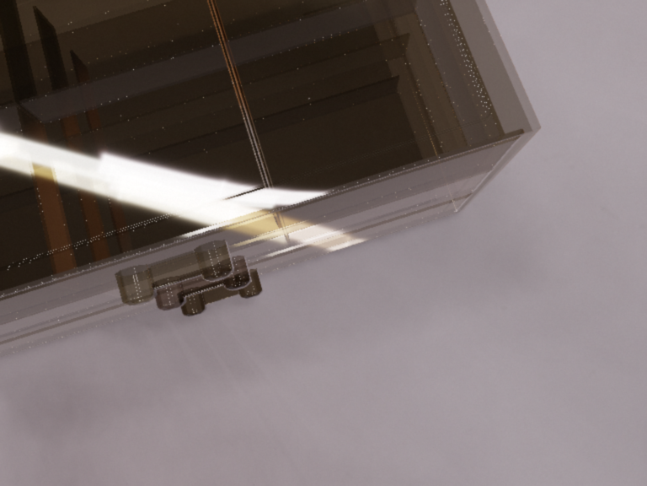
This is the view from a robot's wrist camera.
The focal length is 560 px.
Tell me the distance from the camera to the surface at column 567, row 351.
Approx. 25.3 centimeters

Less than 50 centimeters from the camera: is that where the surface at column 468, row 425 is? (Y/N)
Y

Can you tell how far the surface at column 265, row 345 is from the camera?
Approx. 25.6 centimeters

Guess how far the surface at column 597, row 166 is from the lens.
Approx. 26.9 centimeters

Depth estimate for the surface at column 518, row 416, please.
Approx. 24.8 centimeters

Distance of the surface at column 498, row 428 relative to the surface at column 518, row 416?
Approx. 1.1 centimeters

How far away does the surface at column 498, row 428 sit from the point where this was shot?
Approx. 24.7 centimeters

